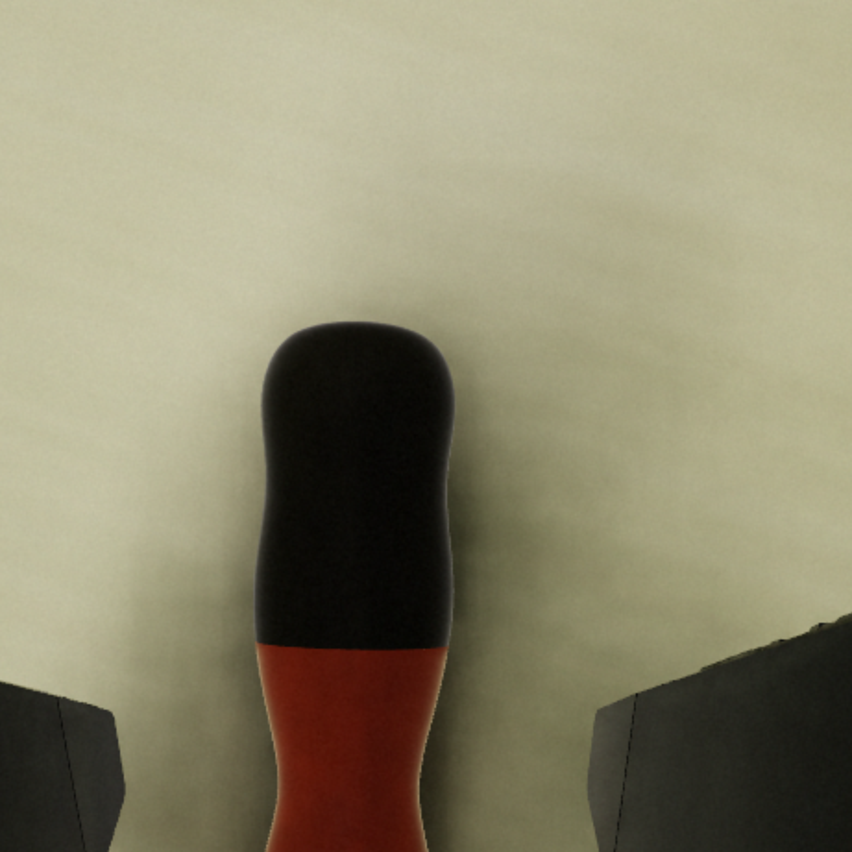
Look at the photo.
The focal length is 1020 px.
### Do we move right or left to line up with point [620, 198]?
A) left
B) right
B

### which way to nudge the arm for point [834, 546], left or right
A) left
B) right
B

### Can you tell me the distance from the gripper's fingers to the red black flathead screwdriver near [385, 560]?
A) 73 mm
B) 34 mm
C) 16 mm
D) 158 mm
B

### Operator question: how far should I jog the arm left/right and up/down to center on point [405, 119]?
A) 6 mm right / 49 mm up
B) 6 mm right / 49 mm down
A

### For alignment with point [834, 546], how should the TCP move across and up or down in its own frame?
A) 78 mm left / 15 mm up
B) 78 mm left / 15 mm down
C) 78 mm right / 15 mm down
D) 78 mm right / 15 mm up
C

